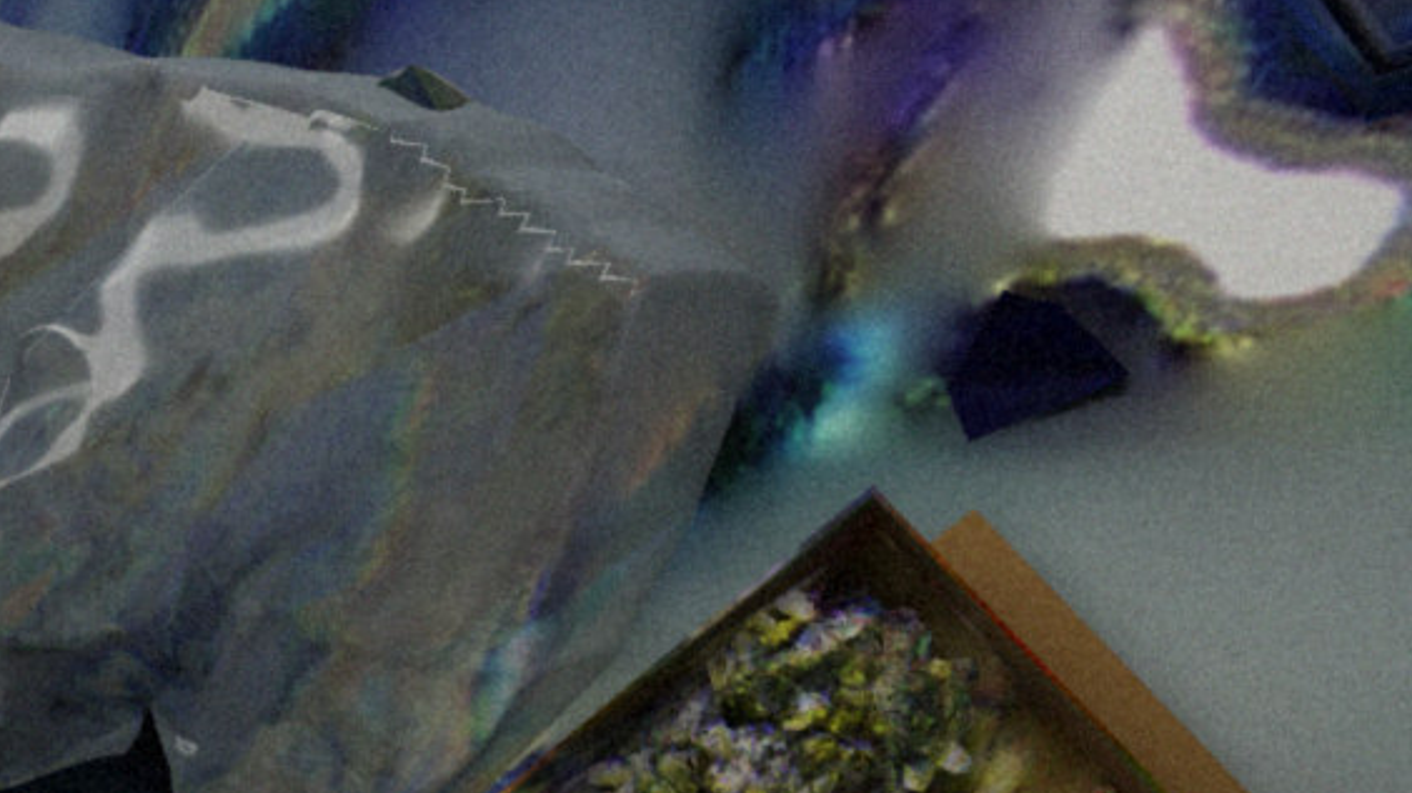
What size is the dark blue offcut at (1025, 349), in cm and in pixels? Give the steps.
Actual span ≈ 6.9 cm
Opposite edges: (951, 380), (1083, 326)
Span in the image = √((1083 - 951)² + (380 - 326)²) = 143 px
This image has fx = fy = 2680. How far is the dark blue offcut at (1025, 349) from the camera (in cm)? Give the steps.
Depth = focal length · actual span / span in the image = 2680 · 6.9 / 143 = 129.3 cm
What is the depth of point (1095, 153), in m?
1.371
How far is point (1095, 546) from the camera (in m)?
1.298
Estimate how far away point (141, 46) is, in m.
1.497
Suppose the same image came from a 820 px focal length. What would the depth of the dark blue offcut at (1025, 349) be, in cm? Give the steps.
Depth = focal length · actual span / span in the image = 820 · 6.9 / 143 = 39.6 cm
